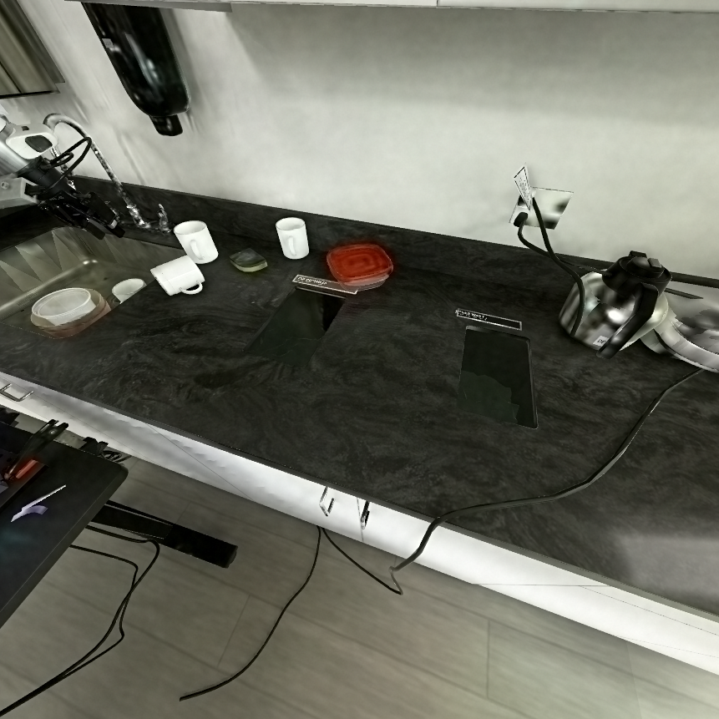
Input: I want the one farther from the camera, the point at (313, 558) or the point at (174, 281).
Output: point at (313, 558)
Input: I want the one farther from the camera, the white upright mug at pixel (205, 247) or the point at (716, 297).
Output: white upright mug at pixel (205, 247)
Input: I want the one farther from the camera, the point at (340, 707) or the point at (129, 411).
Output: point at (340, 707)
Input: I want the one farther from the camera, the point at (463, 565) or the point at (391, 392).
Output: point at (463, 565)
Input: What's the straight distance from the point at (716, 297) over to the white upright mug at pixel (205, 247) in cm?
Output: 119.1
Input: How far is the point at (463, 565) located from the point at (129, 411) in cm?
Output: 84.6
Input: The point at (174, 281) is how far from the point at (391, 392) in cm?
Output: 57.7
